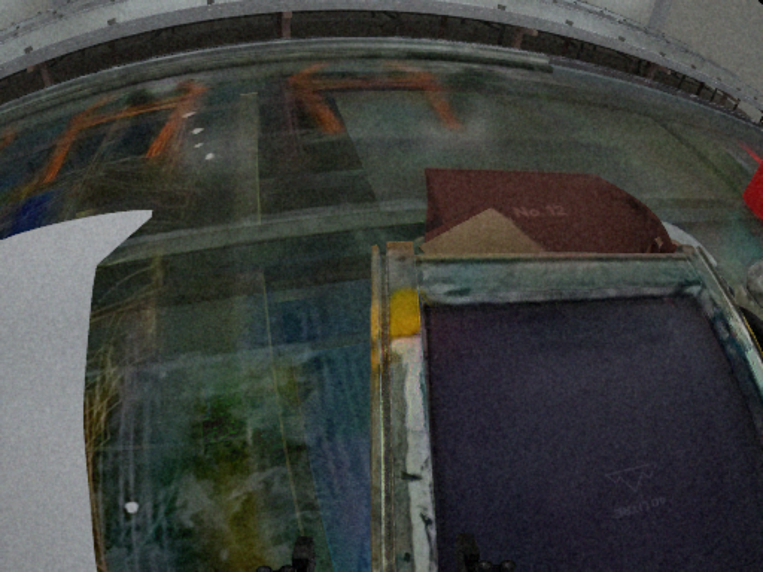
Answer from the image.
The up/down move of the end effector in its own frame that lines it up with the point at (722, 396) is 0.9 inches up.
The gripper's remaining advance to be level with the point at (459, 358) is 6.0 inches.
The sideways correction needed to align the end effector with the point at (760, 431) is 13.9 inches right.
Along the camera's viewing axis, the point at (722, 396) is 10.4 inches out.
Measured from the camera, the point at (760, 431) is 9.0 inches away.
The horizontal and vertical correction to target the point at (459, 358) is 2.6 inches right and 2.7 inches up.
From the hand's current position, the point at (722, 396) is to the right.
